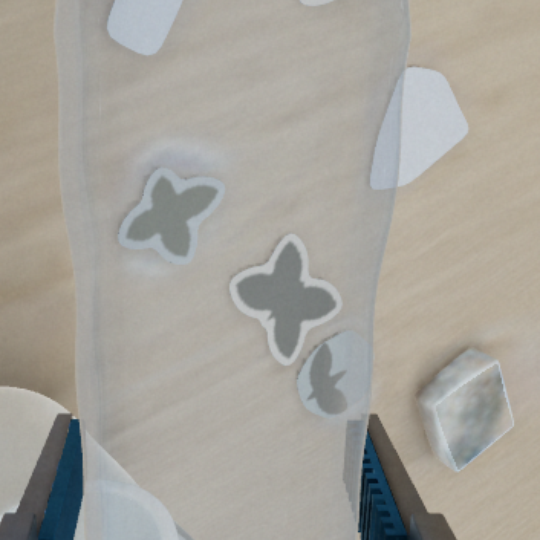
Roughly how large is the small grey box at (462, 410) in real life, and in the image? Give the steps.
Physical size ≈ 5.9 cm
Edges: (428, 438), (503, 377)
Apparent size = √((503 - 428)² + (438 - 377)²) = 97 px
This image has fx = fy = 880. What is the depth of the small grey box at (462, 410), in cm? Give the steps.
Depth = focal length × physical size / apparent size = 880 × 5.9 / 97 = 53.5 cm
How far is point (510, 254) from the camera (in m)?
0.530
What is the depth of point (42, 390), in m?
0.394
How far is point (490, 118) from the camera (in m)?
0.475
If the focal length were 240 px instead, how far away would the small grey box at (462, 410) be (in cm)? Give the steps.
Depth = focal length × physical size / apparent size = 240 × 5.9 / 97 = 14.6 cm
